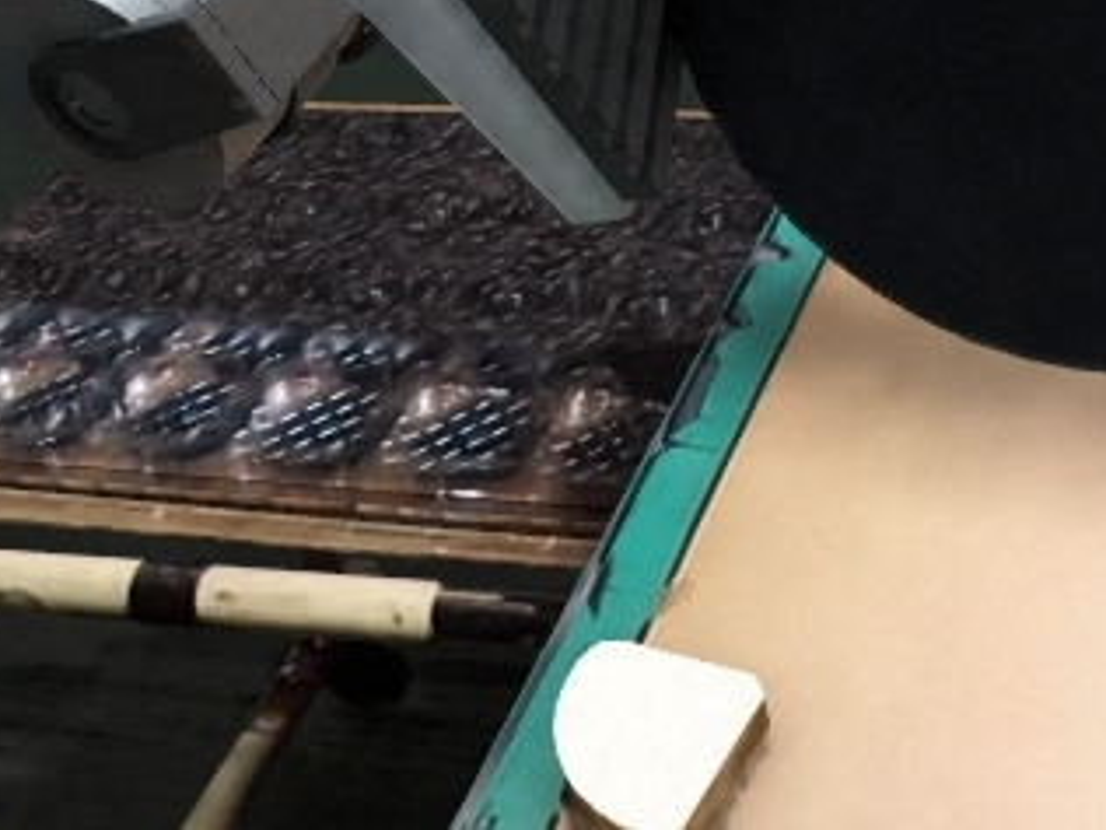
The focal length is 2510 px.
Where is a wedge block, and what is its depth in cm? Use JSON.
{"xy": [663, 716], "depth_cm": 55.7}
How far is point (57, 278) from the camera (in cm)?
130.8
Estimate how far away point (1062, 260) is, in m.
0.165
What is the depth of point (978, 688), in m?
0.569
